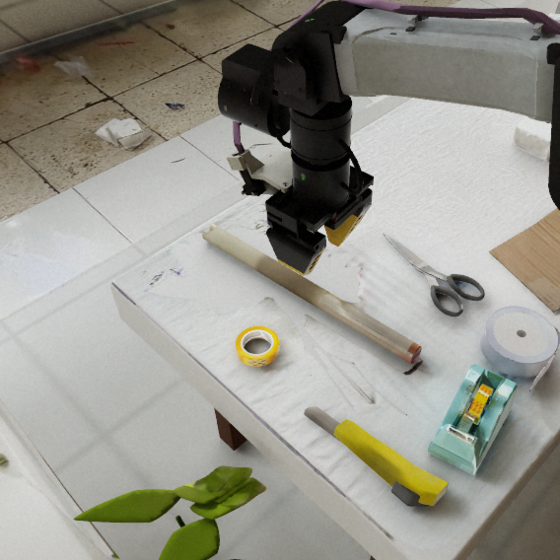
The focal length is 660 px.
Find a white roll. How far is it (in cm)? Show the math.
Location: (520, 353)
Endpoints: (488, 317), (550, 365)
Span in pixels = sqrt((550 - 488)^2 + (365 - 317)^2) = 78 px
Physical span: about 8.6 cm
Distance = focal length * physical span / span in pixels = 660 * 8.6 / 78 = 72.8 cm
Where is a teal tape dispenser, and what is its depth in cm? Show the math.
Location: (480, 421)
Endpoints: (451, 463), (497, 374)
Span in pixels = sqrt((497 - 451)^2 + (463 - 374)^2) = 100 px
Physical span: about 10.6 cm
Distance = focal length * physical span / span in pixels = 660 * 10.6 / 100 = 70.0 cm
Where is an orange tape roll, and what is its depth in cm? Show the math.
Location: (252, 358)
Endpoints: (235, 346), (279, 346)
Span in pixels = 279 - 235 = 44 px
Physical span: about 4.8 cm
Distance = focal length * physical span / span in pixels = 660 * 4.8 / 44 = 72.0 cm
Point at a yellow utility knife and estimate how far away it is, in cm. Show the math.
Location: (379, 456)
Endpoints: (303, 415), (438, 500)
Span in pixels = sqrt((438 - 303)^2 + (500 - 415)^2) = 160 px
Physical span: about 16.2 cm
Distance = focal length * physical span / span in pixels = 660 * 16.2 / 160 = 66.8 cm
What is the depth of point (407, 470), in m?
0.64
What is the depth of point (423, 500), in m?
0.63
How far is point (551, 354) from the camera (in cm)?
73.7
